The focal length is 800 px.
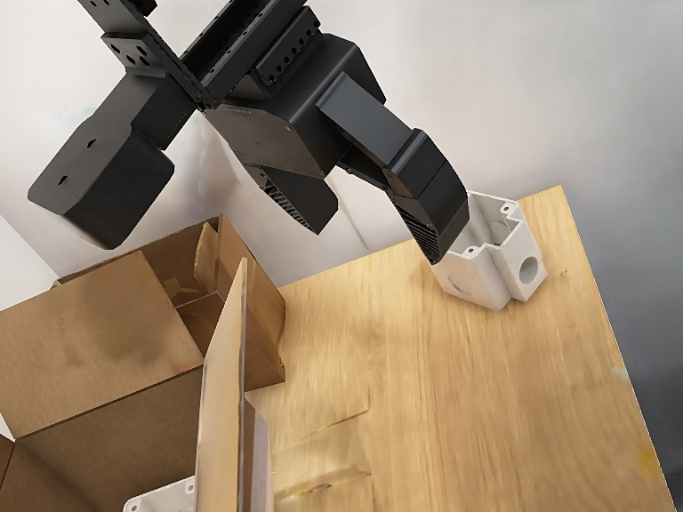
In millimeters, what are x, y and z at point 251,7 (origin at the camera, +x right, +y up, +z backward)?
(-45, 123, -396)

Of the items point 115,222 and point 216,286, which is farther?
point 216,286

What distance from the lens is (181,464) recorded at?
49.5cm

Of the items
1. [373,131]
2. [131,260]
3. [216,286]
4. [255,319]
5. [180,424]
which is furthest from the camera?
[255,319]

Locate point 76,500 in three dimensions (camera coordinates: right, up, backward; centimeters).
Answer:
(-16.6, -15.3, -50.4)

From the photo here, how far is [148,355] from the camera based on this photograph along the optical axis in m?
0.45

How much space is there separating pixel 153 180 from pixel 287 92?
79 millimetres

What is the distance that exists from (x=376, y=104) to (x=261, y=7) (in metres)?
0.07

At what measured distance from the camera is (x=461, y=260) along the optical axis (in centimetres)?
52.6

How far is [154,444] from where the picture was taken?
0.48m

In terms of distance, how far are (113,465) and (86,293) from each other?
117mm

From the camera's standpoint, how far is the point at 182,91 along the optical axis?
1.121 feet

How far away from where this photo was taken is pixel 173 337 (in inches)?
17.43

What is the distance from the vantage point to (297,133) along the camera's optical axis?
36.7 cm

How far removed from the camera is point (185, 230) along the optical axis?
618mm

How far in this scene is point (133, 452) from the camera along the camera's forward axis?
0.49 meters

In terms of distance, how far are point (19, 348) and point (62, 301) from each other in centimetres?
4.1

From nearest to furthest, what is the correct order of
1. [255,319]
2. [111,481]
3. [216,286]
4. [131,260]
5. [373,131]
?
1. [373,131]
2. [131,260]
3. [111,481]
4. [216,286]
5. [255,319]

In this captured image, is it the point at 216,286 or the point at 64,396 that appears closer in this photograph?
the point at 64,396

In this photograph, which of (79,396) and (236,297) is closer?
(236,297)

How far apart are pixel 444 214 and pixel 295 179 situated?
0.405 feet

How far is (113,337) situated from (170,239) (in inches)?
7.28

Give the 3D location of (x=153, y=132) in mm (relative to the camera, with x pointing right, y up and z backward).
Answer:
(-79, 52, -338)
